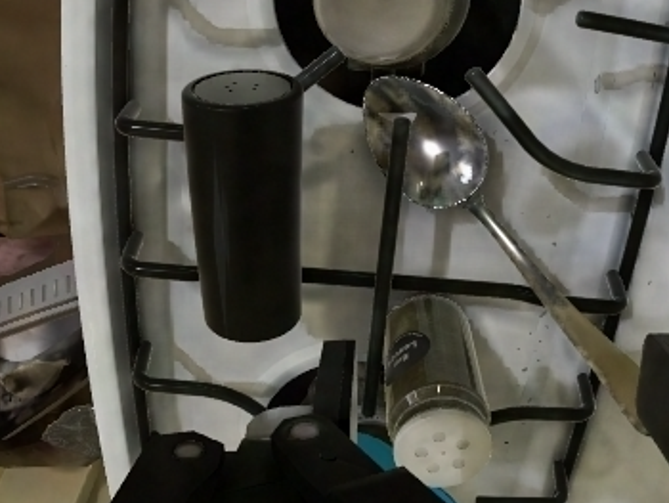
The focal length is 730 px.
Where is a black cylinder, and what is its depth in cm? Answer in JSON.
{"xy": [230, 192], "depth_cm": 22.5}
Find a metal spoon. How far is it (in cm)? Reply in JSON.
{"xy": [432, 165], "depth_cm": 30.8}
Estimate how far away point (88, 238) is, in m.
0.297
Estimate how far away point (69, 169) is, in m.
0.284
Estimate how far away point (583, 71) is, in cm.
30.5
